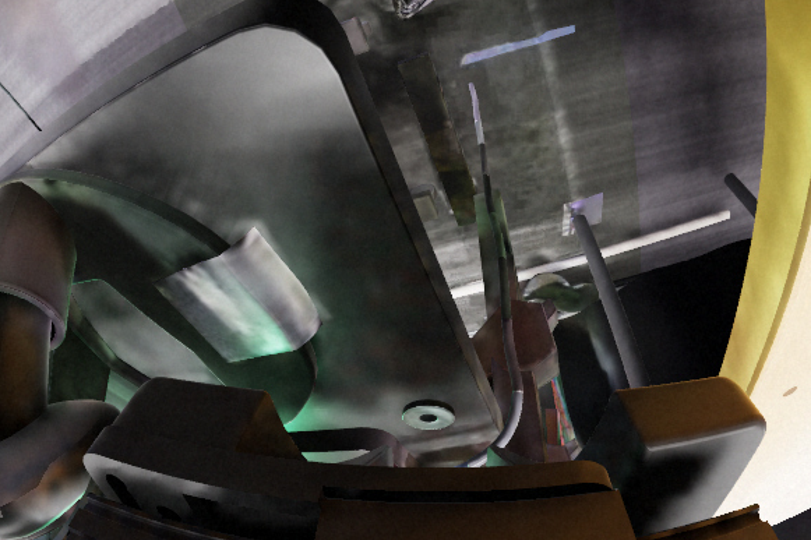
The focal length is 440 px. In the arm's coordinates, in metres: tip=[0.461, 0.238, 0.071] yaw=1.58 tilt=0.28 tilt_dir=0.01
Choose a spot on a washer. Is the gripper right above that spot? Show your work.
Washer: pixel (440, 417)
Where the gripper would land: (439, 417)
Offset right in the picture ≈ 0.000 m
Offset up in the picture ≈ 0.000 m
Picture right, in the arm's axes = (cos(yaw), sin(yaw)) = (cos(1.58), sin(1.58)) = (-0.009, 1.000)
Picture up, in the arm's axes = (-sin(yaw), cos(yaw)) = (-1.000, -0.009)
Move = offset right × picture right + offset up × picture up = 0.000 × (-0.009, 1.000) + 0.000 × (-1.000, -0.009) = (0.000, 0.000) m
New position = tip + move = (0.461, 0.238) + (0.000, 0.000) = (0.461, 0.238) m
Length of the move = √(0.000² + 0.000²) = 0.000 m
Lined up (within 0.02 m)? 0.000 < 0.02, so yes
